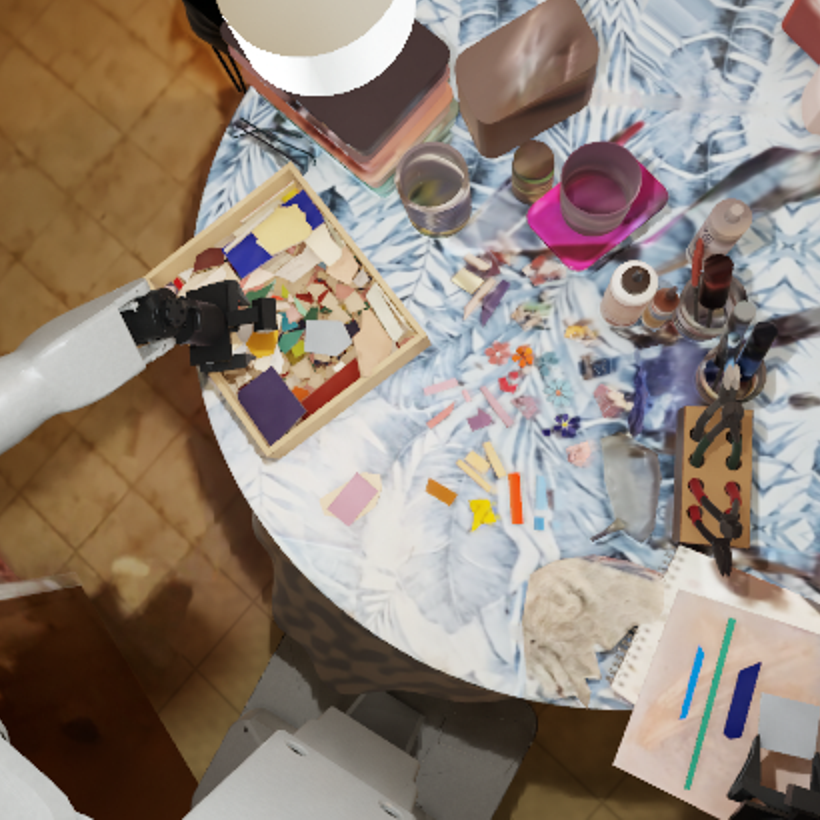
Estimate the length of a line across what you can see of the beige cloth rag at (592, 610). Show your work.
True size ≈ 19.2 cm
Endpoints: (576, 697), (603, 556)
Size in the image = √((603 − 576)² + (697 − 556)²) = 144 px
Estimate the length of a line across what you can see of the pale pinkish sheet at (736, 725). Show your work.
True size ≈ 26.1 cm
Endpoints: (705, 811), (776, 620)
Size in the image = √((776 − 705)² + (811 − 620)²) = 204 px
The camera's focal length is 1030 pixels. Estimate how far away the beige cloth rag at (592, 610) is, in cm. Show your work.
Distance = focal length × true size ÷ size in the image = 1030 × 19.2 ÷ 144 = 137.3 cm
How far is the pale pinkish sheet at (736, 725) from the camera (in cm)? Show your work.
Distance = focal length × true size ÷ size in the image = 1030 × 26.1 ÷ 204 = 131.8 cm
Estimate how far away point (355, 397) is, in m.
1.504
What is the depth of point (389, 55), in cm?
38.4
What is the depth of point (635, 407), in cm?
143.3
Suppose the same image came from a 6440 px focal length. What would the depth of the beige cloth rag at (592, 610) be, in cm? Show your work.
Distance = focal length × true size ÷ size in the image = 6440 × 19.2 ÷ 144 = 858.7 cm
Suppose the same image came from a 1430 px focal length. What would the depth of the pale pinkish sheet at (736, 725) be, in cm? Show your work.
Distance = focal length × true size ÷ size in the image = 1430 × 26.1 ÷ 204 = 183.0 cm
